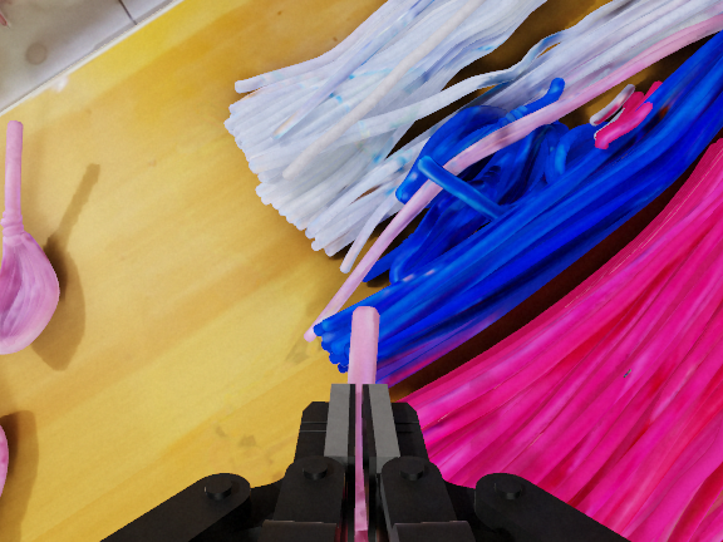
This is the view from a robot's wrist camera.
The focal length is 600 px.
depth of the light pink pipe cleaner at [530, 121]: 0.30 meters
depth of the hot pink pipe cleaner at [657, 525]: 0.23 meters
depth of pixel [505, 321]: 0.32 meters
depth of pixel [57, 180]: 0.34 meters
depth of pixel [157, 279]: 0.33 meters
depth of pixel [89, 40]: 0.87 meters
